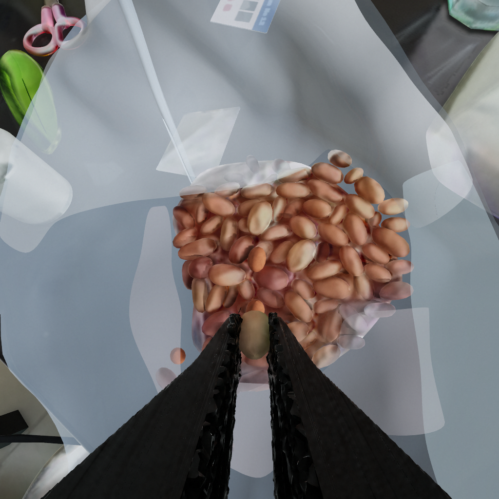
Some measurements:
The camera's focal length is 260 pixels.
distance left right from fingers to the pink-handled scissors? left by 0.189 m
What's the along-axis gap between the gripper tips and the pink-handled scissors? ~0.217 m
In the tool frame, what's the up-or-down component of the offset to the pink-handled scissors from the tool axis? up by 0.147 m
